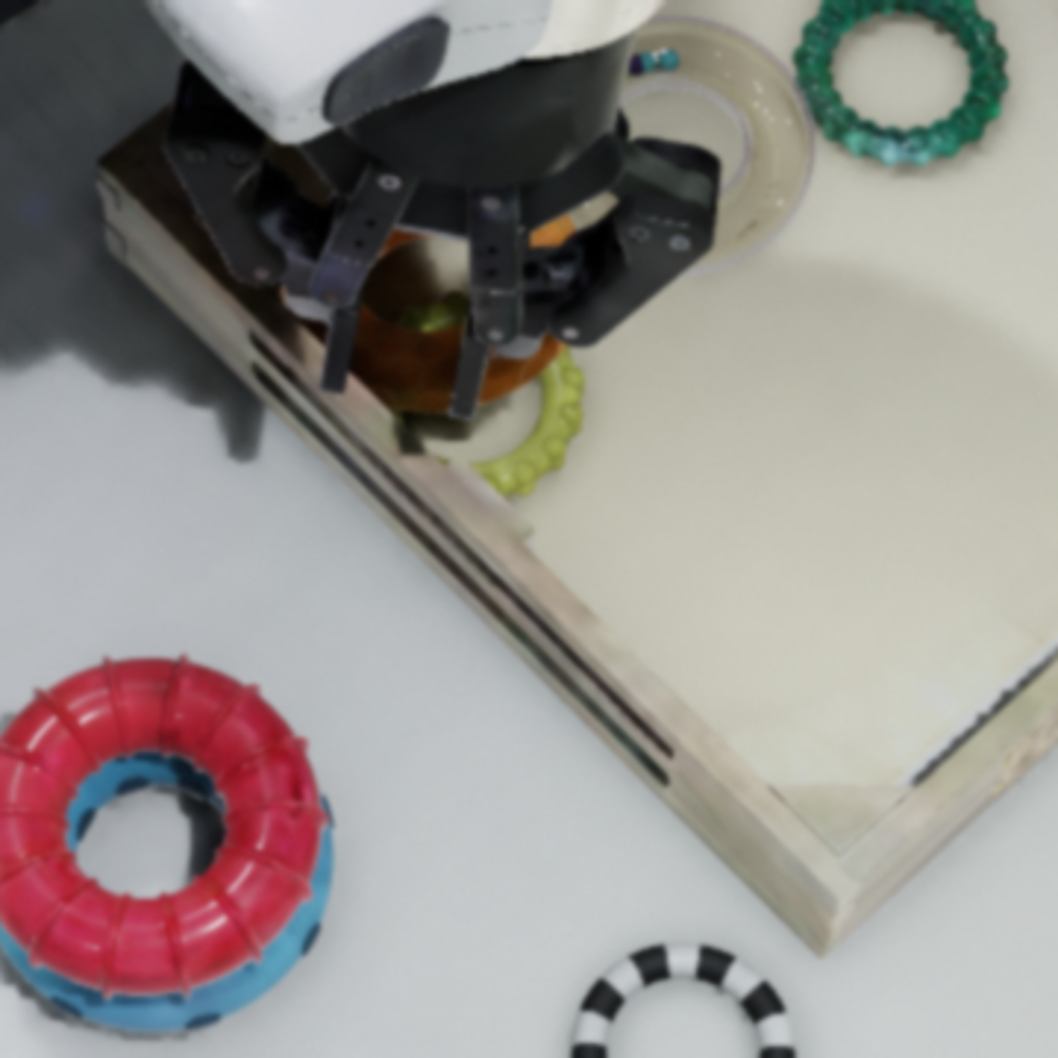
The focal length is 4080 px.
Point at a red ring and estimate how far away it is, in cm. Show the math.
Pixel: (174, 959)
Edge pixels: (75, 673), (215, 978)
Span in pixels = √((215 - 75)² + (978 - 673)²) = 336 px
True span ≈ 9.3 cm
Depth = focal length · true span / span in pixels = 4080 · 9.3 / 336 = 112.9 cm
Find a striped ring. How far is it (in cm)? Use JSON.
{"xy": [633, 971], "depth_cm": 111.9}
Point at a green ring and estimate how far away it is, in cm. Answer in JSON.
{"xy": [836, 24], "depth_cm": 123.6}
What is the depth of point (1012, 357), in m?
1.202
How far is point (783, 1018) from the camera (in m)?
1.114
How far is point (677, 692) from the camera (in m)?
1.159
